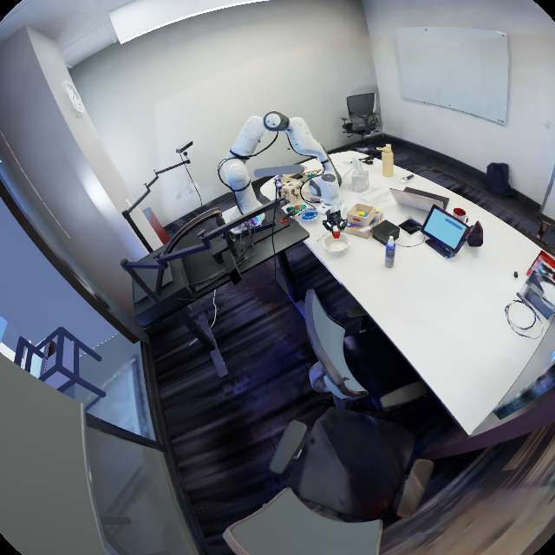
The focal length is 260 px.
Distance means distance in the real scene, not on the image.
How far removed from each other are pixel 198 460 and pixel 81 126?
2.563m

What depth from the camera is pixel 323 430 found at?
1043 mm

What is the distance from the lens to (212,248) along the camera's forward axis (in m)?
1.370

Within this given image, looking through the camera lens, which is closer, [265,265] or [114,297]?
[114,297]

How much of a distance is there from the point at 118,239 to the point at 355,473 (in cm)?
208.9

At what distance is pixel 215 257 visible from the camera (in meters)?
1.342

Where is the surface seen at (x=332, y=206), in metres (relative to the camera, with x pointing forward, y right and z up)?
(1.205, 0.266, 0.341)

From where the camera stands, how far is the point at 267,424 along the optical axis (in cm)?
156.2

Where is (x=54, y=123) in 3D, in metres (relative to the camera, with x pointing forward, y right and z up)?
(1.006, -1.419, 0.978)

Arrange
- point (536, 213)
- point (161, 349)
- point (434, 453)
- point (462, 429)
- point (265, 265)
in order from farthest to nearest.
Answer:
point (265, 265)
point (161, 349)
point (536, 213)
point (434, 453)
point (462, 429)

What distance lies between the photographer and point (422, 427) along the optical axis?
1.263 metres

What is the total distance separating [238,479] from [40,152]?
2516 millimetres

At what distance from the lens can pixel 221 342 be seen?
2.113 m

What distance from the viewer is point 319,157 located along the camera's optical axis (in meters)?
1.209

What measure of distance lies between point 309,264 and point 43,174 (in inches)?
93.02

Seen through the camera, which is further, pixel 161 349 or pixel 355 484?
pixel 161 349

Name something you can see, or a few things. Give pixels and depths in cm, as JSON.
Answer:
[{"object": "silver laptop", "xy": [422, 201], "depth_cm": 135.3}, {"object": "chair", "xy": [355, 450], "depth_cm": 93.5}]

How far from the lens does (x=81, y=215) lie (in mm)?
1456
